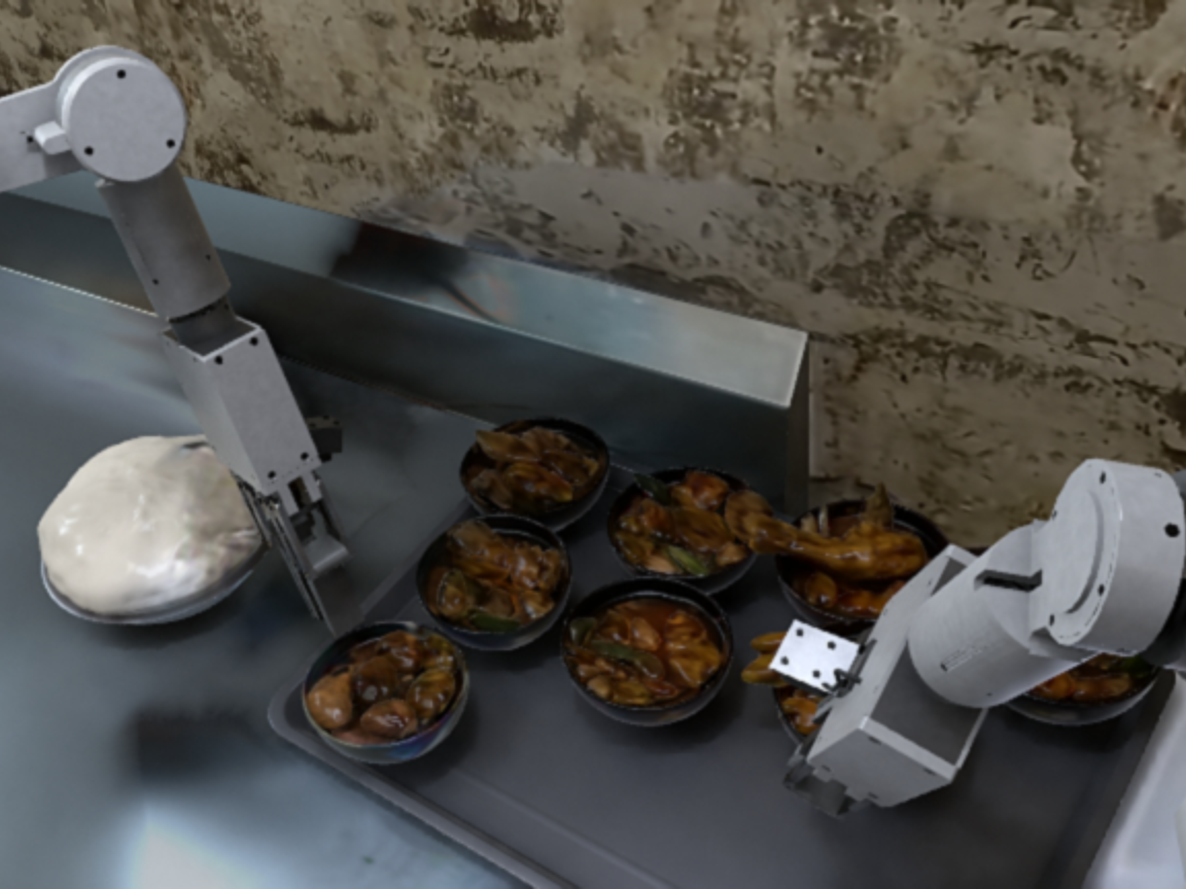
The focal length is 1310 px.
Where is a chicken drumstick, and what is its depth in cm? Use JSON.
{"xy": [861, 540], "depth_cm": 82.7}
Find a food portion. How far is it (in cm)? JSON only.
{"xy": [709, 536], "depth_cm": 88.3}
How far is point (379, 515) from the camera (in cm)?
104.3
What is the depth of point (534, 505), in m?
0.94
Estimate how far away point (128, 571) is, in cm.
94.2
